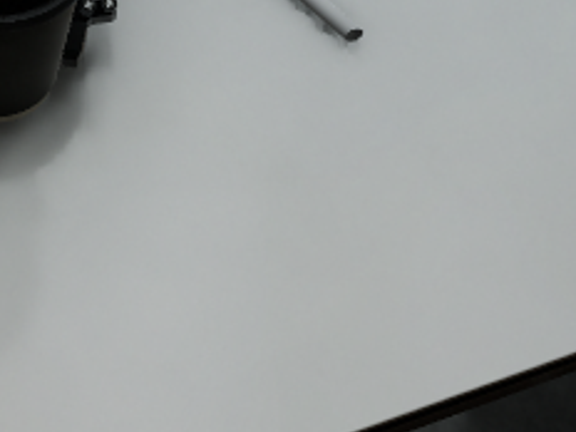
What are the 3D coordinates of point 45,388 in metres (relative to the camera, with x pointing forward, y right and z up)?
(0.666, -0.104, -0.074)

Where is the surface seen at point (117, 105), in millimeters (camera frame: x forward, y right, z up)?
(752, -83, 54)

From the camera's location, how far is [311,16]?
80.0 cm

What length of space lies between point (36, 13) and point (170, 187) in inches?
4.59

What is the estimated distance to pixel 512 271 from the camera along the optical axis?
28.92 inches

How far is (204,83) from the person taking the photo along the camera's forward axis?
2.516 feet

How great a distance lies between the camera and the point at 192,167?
2.424ft

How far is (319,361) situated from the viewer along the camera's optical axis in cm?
69.4

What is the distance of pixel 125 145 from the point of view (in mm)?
740

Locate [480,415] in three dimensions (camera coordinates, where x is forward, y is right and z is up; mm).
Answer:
(1531, 184, -192)

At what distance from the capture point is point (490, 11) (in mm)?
820

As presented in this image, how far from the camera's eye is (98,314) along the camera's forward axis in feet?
2.261

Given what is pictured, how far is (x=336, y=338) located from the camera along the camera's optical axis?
70.1cm
